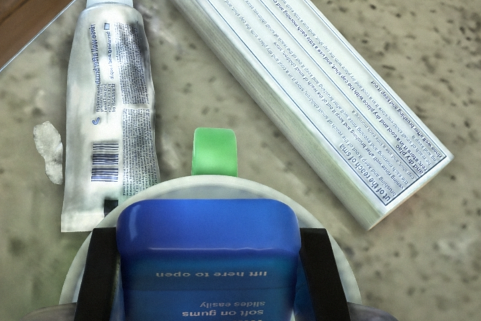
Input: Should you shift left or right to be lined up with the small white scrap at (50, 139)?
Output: Left!
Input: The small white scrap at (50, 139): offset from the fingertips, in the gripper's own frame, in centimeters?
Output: Shift 5.8 centimeters to the left, 2.2 centimeters down and 11.2 centimeters forward.
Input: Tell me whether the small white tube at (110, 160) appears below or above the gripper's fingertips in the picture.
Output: The small white tube at (110, 160) appears above the gripper's fingertips in the picture.
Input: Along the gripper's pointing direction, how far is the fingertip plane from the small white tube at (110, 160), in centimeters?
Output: 10.0 centimeters forward.
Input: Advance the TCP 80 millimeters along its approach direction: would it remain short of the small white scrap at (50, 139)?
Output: Yep
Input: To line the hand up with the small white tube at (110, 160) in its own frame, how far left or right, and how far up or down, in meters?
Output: To center the small white tube at (110, 160) on the tool axis, the gripper moves 0.035 meters to the left and 0.025 meters down.
